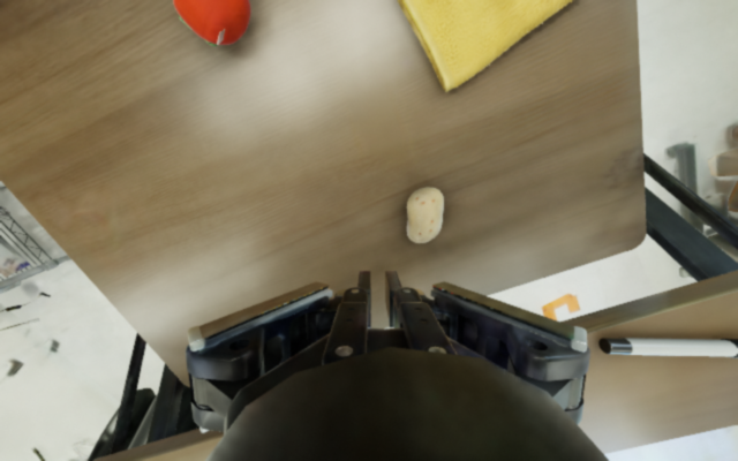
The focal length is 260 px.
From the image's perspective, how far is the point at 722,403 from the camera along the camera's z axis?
20.6cm

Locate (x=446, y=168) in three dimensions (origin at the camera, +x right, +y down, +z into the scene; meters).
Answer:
(0.080, -0.064, 0.268)

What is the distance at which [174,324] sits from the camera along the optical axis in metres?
0.341

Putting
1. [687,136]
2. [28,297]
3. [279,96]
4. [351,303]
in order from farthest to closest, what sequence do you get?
[28,297] → [687,136] → [279,96] → [351,303]

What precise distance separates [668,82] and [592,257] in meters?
1.038

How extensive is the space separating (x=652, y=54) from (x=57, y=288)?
2.468 metres

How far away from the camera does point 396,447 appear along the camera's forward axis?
0.025 meters

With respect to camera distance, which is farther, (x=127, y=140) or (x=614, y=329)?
(x=127, y=140)

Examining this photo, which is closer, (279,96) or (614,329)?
(614,329)

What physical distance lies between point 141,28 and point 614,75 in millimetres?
424

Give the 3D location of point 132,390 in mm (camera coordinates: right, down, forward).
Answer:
(-293, 197, 321)

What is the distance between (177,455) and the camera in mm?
231

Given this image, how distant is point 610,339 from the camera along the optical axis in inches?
6.93

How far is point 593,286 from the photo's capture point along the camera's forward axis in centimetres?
112.7

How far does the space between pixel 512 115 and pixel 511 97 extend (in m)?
0.016

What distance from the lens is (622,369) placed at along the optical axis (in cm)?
19.3

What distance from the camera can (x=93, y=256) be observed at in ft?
1.005
